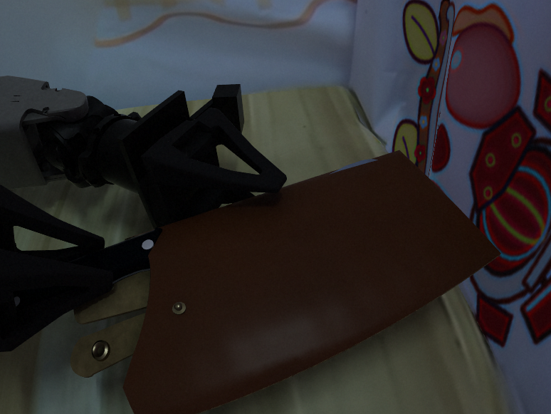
**is the brown leather blade guard @ (203, 288) behind the spot at pixel (182, 103) depth-wise
1) No
2) Yes**
1) No

**I'm checking: the spot at pixel (350, 284) further than 3 inches from the camera?
1) Yes
2) No**
1) Yes

**distance from the spot at pixel (182, 103) to the brown leather blade guard @ (203, 288)?
1) 10.2 inches
2) 18.8 inches
3) 5.5 inches**
3) 5.5 inches

**Is the camera closer to the spot at pixel (27, 227) than to the spot at pixel (95, 237)?
1) Yes
2) No**
1) Yes

